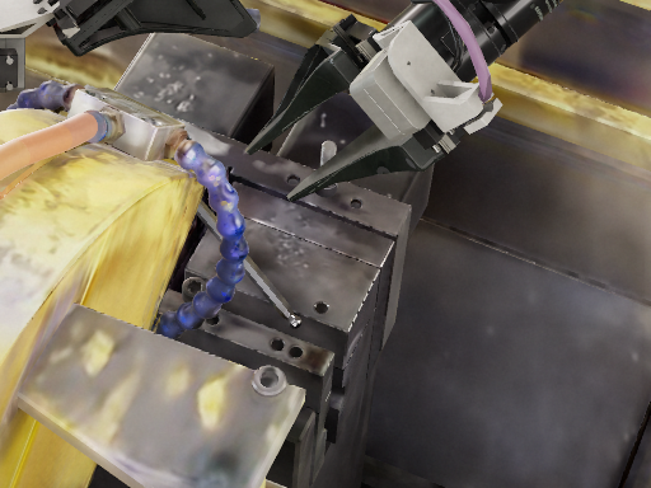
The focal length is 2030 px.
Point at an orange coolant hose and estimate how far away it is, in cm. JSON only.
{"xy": [62, 135], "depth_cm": 98.2}
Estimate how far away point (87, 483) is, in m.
1.088
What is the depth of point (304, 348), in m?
1.267
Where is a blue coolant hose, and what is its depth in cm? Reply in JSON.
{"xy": [206, 173], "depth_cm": 105.2}
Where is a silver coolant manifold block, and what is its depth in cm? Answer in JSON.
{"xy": [148, 148], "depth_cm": 104.1}
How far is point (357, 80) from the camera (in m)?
1.087
